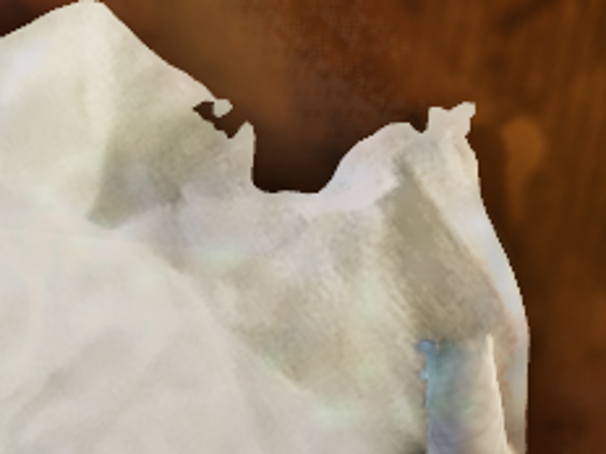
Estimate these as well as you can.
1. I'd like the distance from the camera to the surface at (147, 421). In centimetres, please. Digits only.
16.5
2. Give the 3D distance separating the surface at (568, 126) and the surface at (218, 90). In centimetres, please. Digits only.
4.6
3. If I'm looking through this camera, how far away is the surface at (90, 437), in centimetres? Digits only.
16.5
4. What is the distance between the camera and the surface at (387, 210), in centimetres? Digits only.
16.0
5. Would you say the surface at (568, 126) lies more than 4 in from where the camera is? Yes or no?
Yes.
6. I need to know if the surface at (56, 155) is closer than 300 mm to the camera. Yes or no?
Yes.
